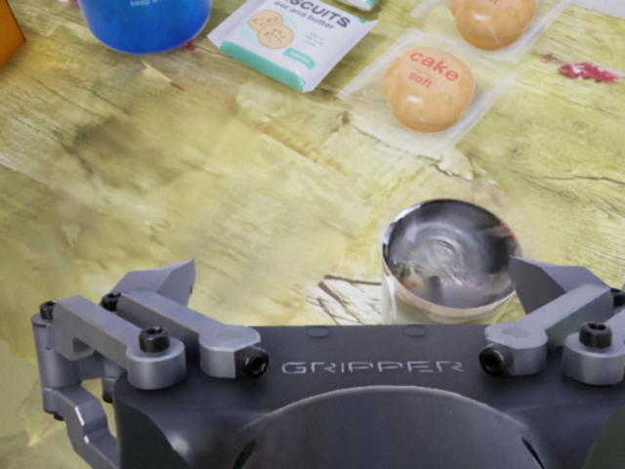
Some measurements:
In this photo, does the wrapped orange cake @ <448, 88> lie less than 0.7 meters from the point the shot was taken from? Yes or no? -> Yes
What's the camera's distance to the white green biscuit pack @ <291, 49>? Measure in meters. -> The depth of the white green biscuit pack @ <291, 49> is 0.497 meters.
I need the actual distance from the white green biscuit pack @ <291, 49> to the wrapped orange cake @ <448, 88>, not the on-screen one. Measure in meters. -> Measured point to point, the white green biscuit pack @ <291, 49> and the wrapped orange cake @ <448, 88> are 0.123 meters apart.
Of the spot at <505, 268> and the spot at <315, 63>, which is a longer way from the camera? -> Seen from the camera, of the spot at <505, 268> and the spot at <315, 63> the further one is the spot at <315, 63>.
Is the spot at <375, 413> nearer the camera than the spot at <494, 381>, or is it the reverse? -> Depth-wise, of the spot at <375, 413> and the spot at <494, 381>, the nearer is the spot at <375, 413>.
Assess if the spot at <469, 248> is at a larger distance from the camera than the spot at <528, 352>. Yes or no? -> Yes
